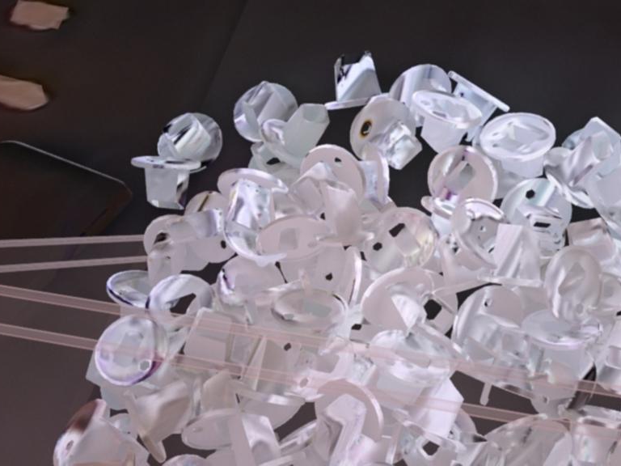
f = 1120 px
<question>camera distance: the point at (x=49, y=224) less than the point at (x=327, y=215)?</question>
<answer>Nope</answer>
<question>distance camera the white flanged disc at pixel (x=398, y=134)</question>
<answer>52.1 cm</answer>
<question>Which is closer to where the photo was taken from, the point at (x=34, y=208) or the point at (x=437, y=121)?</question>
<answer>The point at (x=437, y=121)</answer>
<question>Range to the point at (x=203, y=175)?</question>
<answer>56.4 cm</answer>
